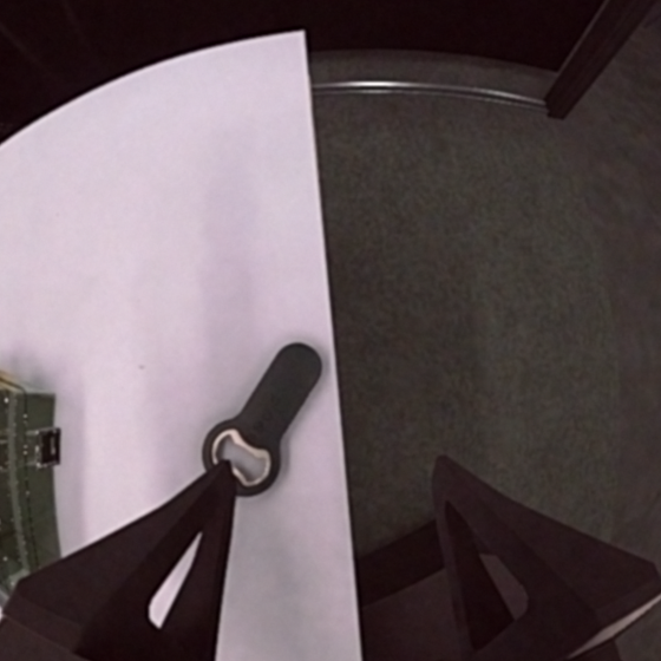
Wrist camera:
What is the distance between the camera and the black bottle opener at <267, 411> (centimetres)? Approximately 17.3 centimetres
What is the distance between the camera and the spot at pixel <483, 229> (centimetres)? Approximately 84.6 centimetres
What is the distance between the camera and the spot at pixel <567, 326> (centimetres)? Approximately 80.8 centimetres
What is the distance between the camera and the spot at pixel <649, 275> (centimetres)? Approximately 81.8 centimetres
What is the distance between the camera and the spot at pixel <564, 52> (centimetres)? Approximately 73.8 centimetres
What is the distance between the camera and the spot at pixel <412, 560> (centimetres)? Approximately 60.0 centimetres
